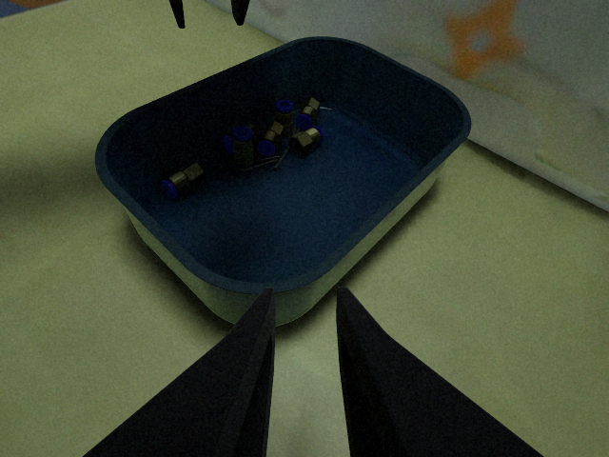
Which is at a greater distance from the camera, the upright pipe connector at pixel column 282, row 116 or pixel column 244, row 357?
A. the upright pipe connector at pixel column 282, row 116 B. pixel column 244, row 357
A. the upright pipe connector at pixel column 282, row 116
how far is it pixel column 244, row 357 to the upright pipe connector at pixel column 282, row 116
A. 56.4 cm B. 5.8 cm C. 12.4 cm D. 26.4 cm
D. 26.4 cm
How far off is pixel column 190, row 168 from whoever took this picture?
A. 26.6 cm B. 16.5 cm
A. 26.6 cm
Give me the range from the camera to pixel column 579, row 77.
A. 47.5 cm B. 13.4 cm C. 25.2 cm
C. 25.2 cm
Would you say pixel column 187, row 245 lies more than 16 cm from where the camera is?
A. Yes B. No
A. Yes
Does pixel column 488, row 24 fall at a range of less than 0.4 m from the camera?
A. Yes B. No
A. Yes
